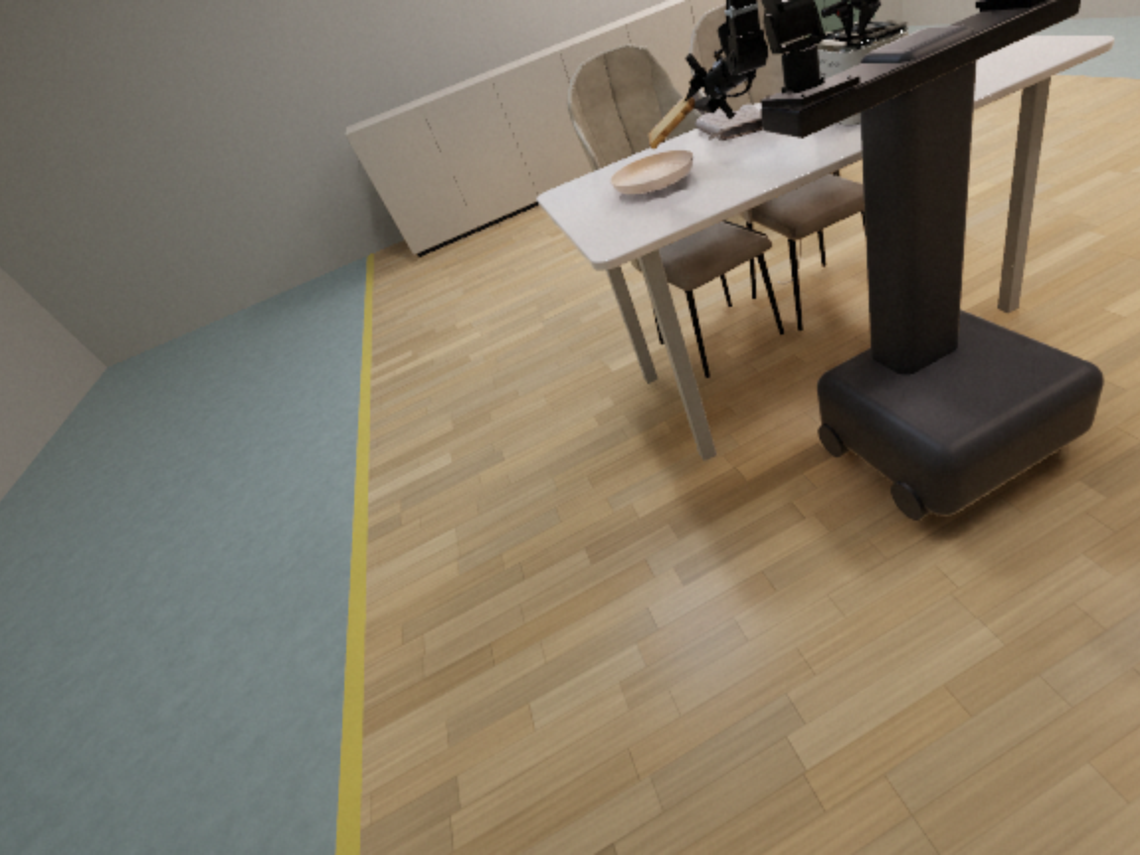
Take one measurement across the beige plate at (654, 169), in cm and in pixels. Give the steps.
Physical size ≈ 23.2 cm
Opposite edges: (613, 185), (692, 159)
Size in pixels = √((692 - 613)² + (185 - 159)²) = 83 px
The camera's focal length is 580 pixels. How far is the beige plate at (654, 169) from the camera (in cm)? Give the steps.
Distance from the camera = focal length · physical size / size in pixels = 580 · 23.2 / 83 = 162.1 cm
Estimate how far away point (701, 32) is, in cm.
194.7
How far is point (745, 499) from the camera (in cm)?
161.0
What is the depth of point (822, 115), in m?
0.977
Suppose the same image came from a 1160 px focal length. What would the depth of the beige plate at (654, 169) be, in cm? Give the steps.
Distance from the camera = focal length · physical size / size in pixels = 1160 · 23.2 / 83 = 324.2 cm
